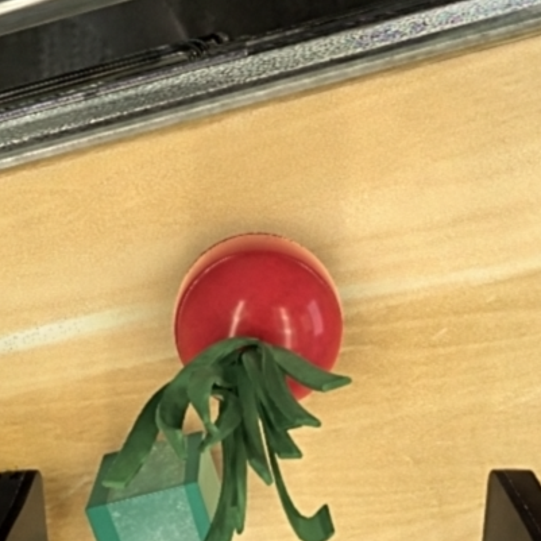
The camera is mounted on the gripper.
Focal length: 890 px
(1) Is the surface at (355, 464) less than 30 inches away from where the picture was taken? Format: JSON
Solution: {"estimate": true}
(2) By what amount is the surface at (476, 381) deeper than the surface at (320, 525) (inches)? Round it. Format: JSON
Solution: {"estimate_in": 5}
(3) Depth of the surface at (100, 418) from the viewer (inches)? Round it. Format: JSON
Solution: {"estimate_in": 12}
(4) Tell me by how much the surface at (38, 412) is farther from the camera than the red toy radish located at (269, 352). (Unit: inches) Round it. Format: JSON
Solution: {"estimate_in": 3}
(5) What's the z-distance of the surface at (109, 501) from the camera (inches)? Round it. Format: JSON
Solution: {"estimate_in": 11}
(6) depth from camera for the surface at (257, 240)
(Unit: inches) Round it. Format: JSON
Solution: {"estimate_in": 10}
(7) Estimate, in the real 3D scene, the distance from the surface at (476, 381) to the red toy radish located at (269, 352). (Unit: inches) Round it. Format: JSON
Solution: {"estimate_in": 4}
